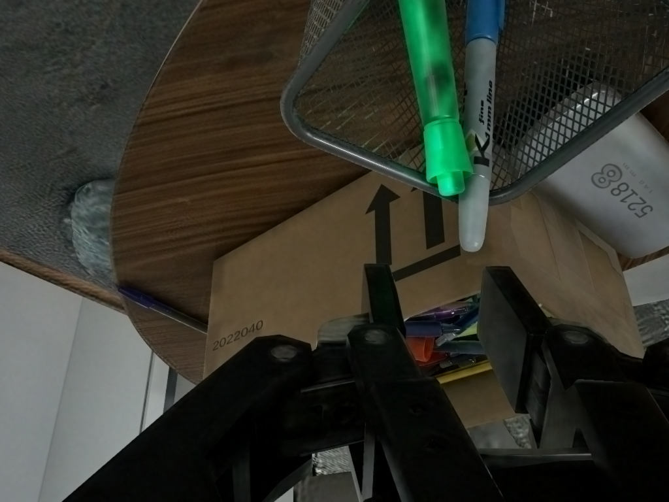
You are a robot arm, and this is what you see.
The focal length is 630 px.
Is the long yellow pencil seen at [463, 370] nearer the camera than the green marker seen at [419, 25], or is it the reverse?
the green marker

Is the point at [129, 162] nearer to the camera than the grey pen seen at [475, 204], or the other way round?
the grey pen seen at [475, 204]

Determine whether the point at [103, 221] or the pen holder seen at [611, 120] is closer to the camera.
the pen holder seen at [611, 120]

